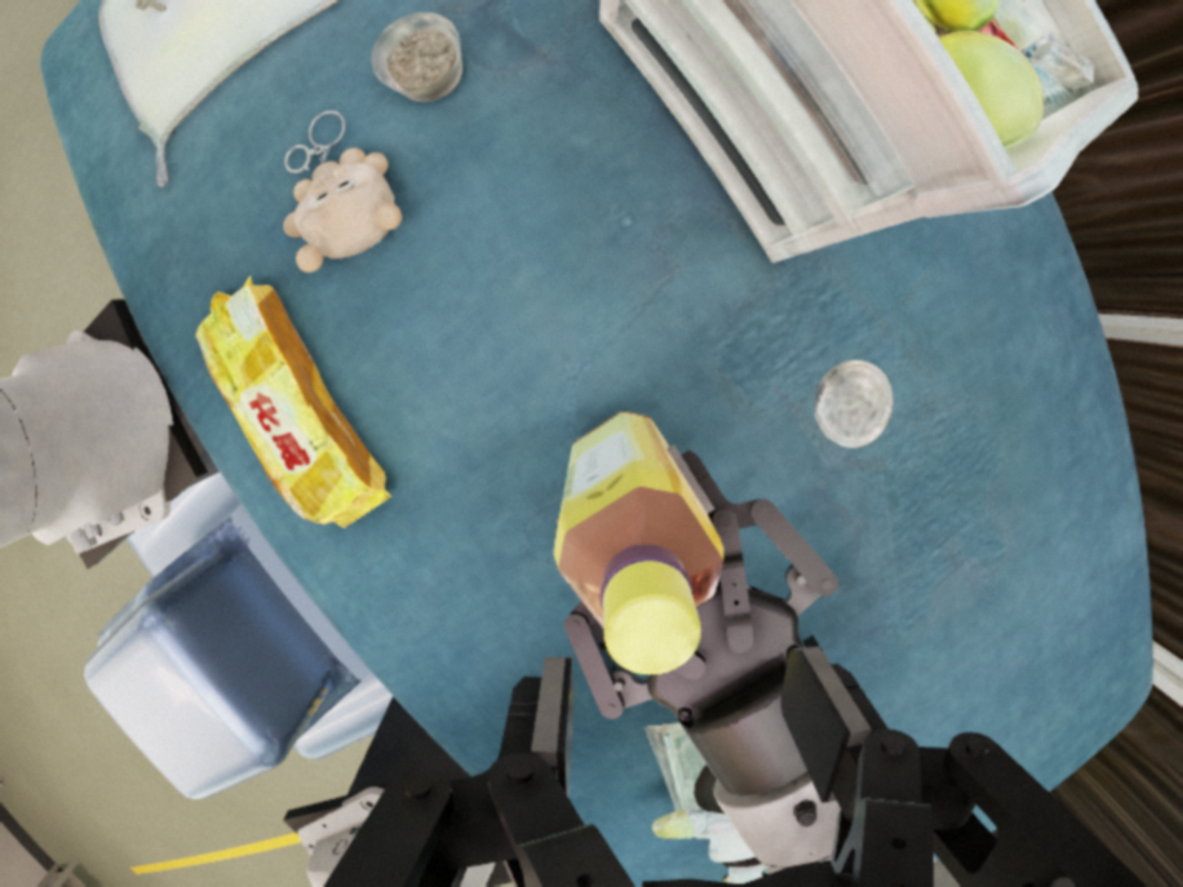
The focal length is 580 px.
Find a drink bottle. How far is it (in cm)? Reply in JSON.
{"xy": [650, 501], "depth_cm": 21.1}
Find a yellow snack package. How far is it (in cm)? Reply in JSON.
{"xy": [268, 344], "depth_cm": 33.8}
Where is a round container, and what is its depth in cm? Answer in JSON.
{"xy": [430, 63], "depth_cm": 31.1}
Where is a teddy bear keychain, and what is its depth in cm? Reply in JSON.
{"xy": [328, 210], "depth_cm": 30.4}
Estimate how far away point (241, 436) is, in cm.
39.4
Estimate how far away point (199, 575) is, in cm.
48.9
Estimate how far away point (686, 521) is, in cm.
21.2
